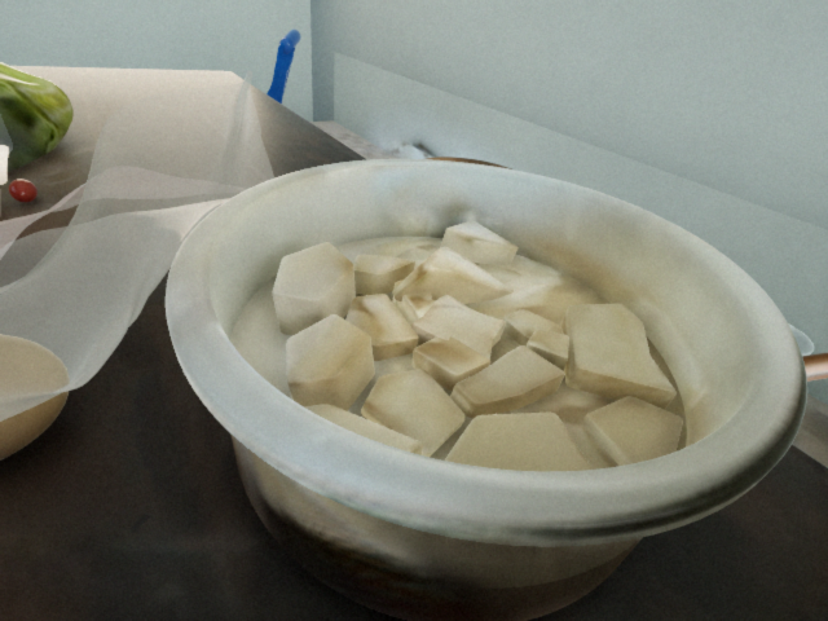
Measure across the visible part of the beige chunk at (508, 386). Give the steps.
True size ≈ 2.0 cm
Edge pixels: (494, 362), (520, 407)
Apparent size = sqrt((520 - 494)^2 + (407 - 362)^2) = 52 px
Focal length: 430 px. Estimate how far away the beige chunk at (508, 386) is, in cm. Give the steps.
Distance = focal length * true size / apparent size = 430 * 2.0 / 52 = 16.5 cm
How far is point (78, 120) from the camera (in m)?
0.55
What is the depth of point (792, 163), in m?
1.12
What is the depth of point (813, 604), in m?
0.18
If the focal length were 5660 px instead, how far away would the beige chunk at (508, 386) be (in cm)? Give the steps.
Distance = focal length * true size / apparent size = 5660 * 2.0 / 52 = 217.7 cm
